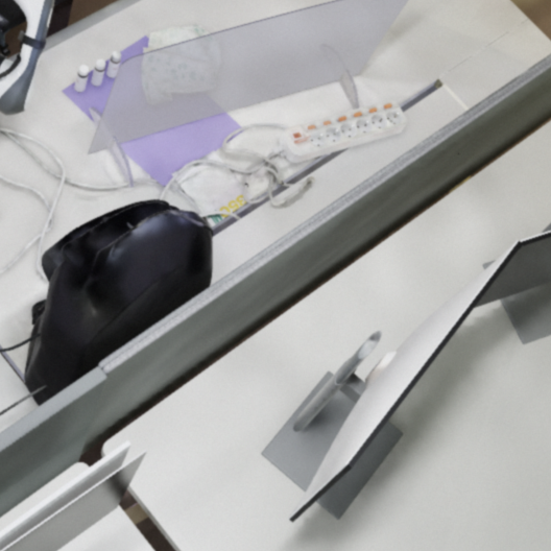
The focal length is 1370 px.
Prompt: Depth-wise, the point at (121, 216) or the point at (187, 368): which comes first?
Response: I'd say the point at (121, 216).

Prompt: What depth would a depth sensor at the camera report for the point at (351, 332)?
Response: Its depth is about 2.92 m.

Prompt: Report the point-to-point distance between the white power strip located at (387, 116) and the divider screen located at (253, 70).
Response: approx 0.39 m

Prompt: The point at (146, 18) or the point at (98, 394), farther from camera?
Response: The point at (146, 18), I'd say.

Prompt: For this image, determine the depth of the white power strip located at (387, 116).
Response: 3.17 m.

